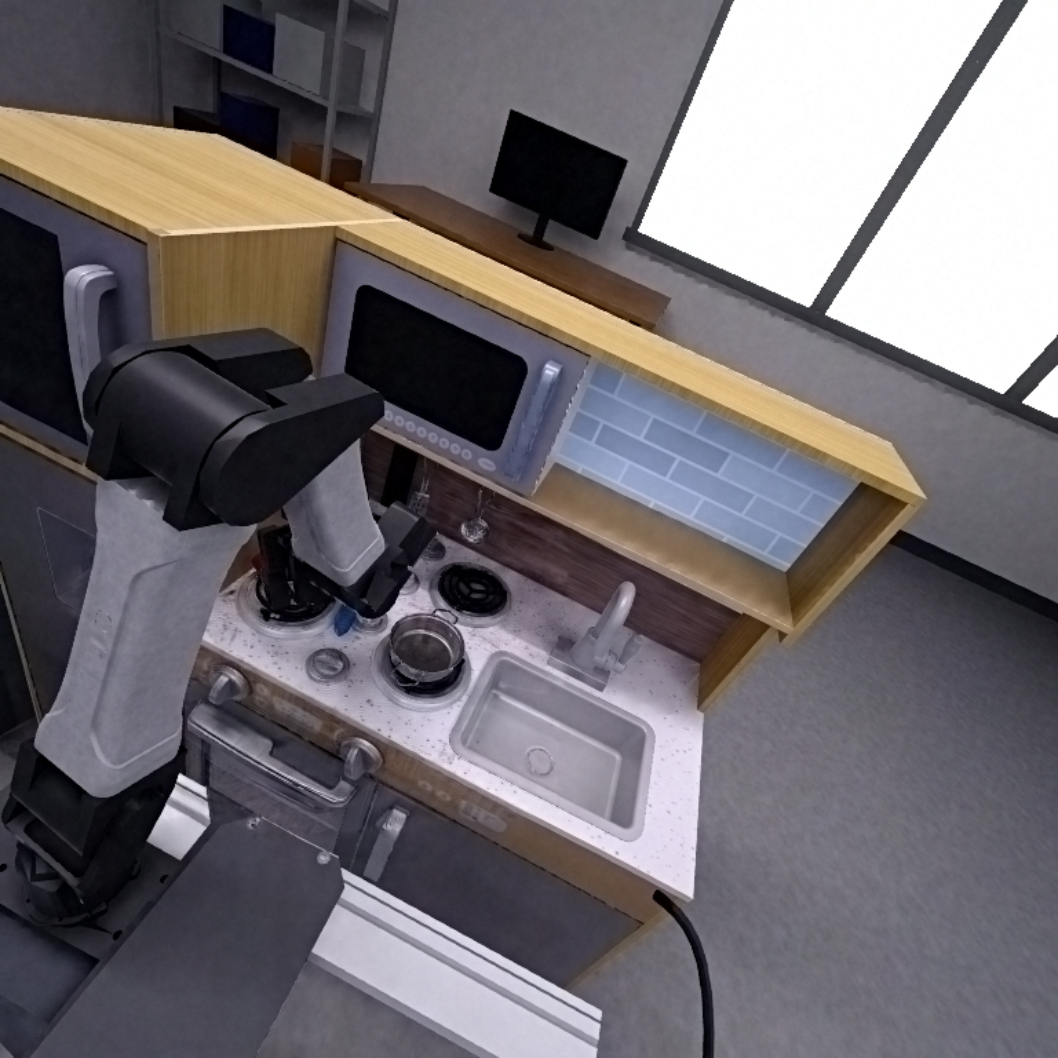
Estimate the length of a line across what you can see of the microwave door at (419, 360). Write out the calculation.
Physical size ≈ 30.9 cm
Edges: (328, 318), (560, 426)
Size in the image = sqrt((560 - 328)^2 + (426 - 318)^2) = 256 px
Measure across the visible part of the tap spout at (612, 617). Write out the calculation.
Physical size ≈ 10.1 cm
Edges: (593, 652), (632, 584)
Size in the image = sqrt((632 - 593)^2 + (652 - 584)^2) = 78 px
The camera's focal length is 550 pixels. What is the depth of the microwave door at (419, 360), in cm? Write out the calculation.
Distance from the camera = focal length * physical size / size in the image = 550 * 30.9 / 256 = 66.4 cm
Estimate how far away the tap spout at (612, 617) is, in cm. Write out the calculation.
Distance from the camera = focal length * physical size / size in the image = 550 * 10.1 / 78 = 71.2 cm
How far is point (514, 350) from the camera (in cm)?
61.7
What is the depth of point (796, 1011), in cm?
115.3
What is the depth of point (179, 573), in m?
0.296
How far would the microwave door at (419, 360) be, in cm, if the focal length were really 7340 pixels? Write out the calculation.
Distance from the camera = focal length * physical size / size in the image = 7340 * 30.9 / 256 = 886.0 cm
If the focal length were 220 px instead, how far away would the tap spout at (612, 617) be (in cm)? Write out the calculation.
Distance from the camera = focal length * physical size / size in the image = 220 * 10.1 / 78 = 28.5 cm
